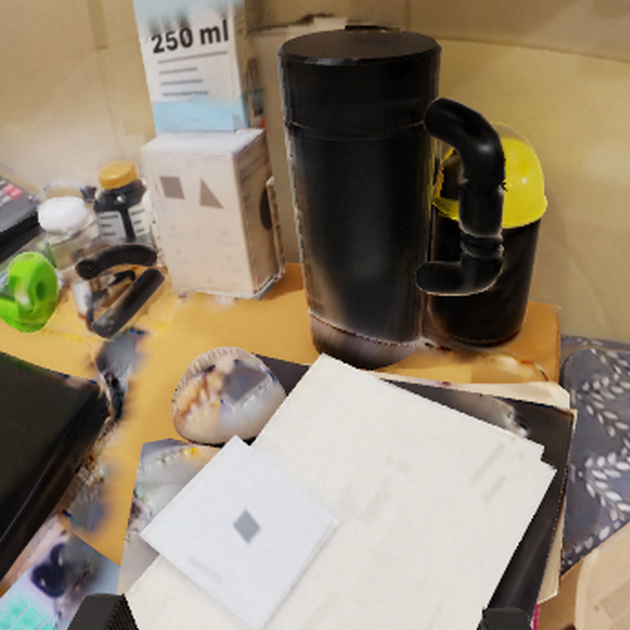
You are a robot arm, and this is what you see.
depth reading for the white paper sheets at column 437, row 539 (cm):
29.4
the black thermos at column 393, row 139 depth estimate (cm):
34.6
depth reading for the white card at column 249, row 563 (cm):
28.7
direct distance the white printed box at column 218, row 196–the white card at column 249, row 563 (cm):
30.2
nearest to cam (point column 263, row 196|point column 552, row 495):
point column 552, row 495
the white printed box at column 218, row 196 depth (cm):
48.9
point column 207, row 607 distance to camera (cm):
27.2
